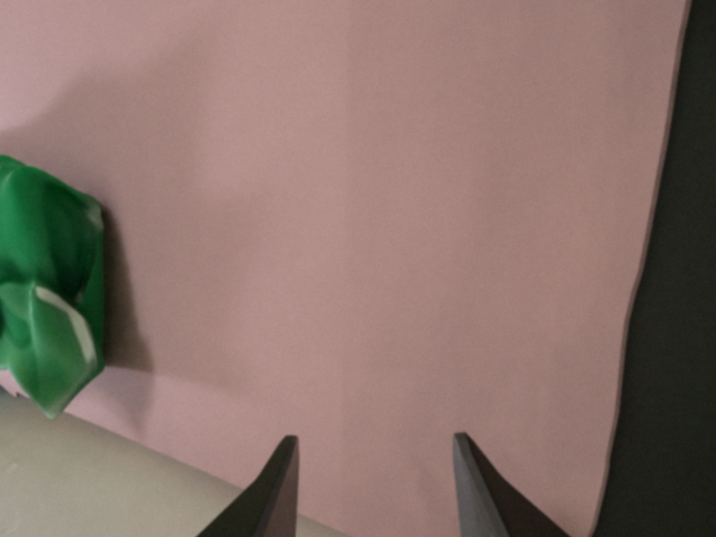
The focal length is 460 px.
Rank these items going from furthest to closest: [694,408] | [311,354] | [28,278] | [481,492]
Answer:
[28,278] > [311,354] > [694,408] > [481,492]

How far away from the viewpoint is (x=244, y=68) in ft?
0.956

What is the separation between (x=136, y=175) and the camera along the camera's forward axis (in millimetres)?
361

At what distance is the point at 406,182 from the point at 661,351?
0.161 meters

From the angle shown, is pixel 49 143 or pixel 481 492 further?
pixel 49 143

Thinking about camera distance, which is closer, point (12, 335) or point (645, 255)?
point (645, 255)

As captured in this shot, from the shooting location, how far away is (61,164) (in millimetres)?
398

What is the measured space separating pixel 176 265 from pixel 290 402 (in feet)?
0.463

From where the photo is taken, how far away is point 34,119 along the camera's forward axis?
0.398 m

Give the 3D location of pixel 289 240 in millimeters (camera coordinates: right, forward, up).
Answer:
(-46, 309, 19)

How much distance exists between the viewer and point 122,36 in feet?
1.082

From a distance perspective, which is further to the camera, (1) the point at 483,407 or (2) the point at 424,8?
(1) the point at 483,407

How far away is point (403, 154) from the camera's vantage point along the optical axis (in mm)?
259

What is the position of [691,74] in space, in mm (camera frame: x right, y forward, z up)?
(148, 201, 86)

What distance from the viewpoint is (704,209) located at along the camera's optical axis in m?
0.211

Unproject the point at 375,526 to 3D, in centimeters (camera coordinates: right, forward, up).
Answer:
(1.3, 34.3, -19.3)

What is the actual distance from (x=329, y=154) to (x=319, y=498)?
0.866 ft

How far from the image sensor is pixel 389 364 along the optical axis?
30.0 cm

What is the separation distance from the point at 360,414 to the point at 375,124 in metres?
0.193

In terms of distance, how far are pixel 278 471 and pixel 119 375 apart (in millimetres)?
364

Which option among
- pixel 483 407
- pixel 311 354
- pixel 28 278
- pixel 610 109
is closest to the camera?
pixel 610 109

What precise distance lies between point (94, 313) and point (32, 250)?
0.228 feet

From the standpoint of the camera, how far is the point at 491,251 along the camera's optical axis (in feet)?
0.830
